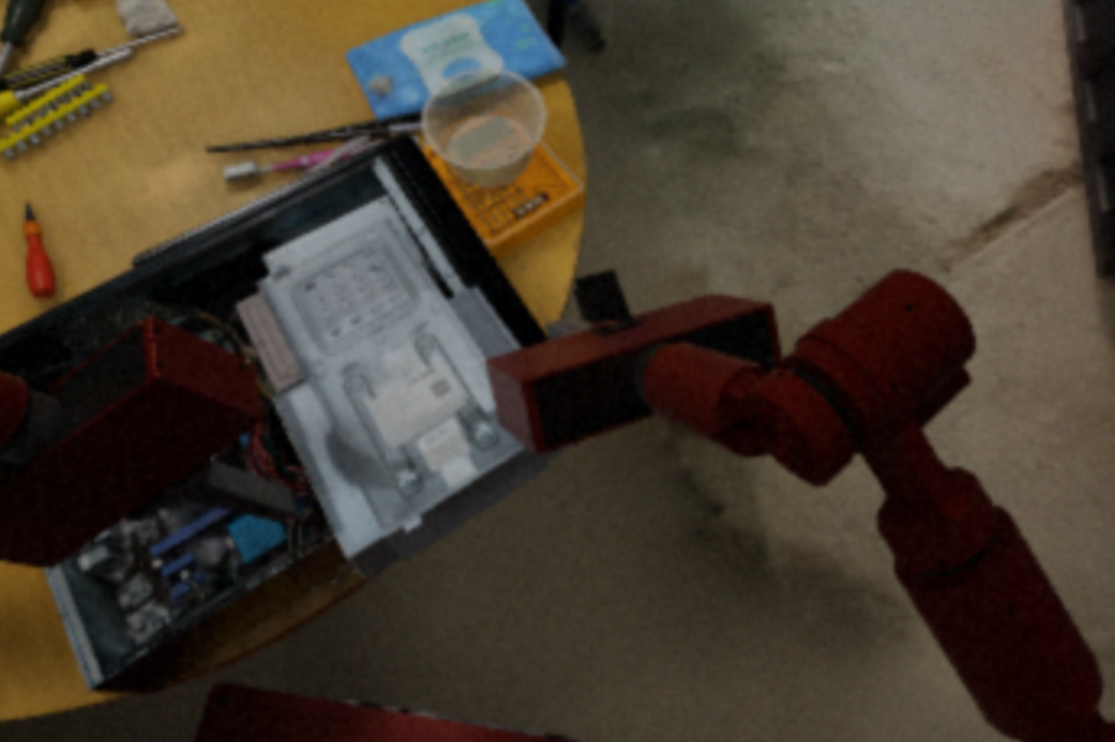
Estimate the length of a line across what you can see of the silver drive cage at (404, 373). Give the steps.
True span ≈ 17.1 cm
Edges: (291, 443), (499, 315)
Span in the image = √((499 - 291)² + (443 - 315)²) = 244 px
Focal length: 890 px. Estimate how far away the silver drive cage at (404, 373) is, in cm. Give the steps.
Depth = focal length × true span / span in the image = 890 × 17.1 / 244 = 62.4 cm
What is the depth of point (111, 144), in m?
0.871
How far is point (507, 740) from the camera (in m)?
1.031
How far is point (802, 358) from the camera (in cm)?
38.3
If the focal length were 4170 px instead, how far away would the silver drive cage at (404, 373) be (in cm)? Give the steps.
Depth = focal length × true span / span in the image = 4170 × 17.1 / 244 = 292.2 cm
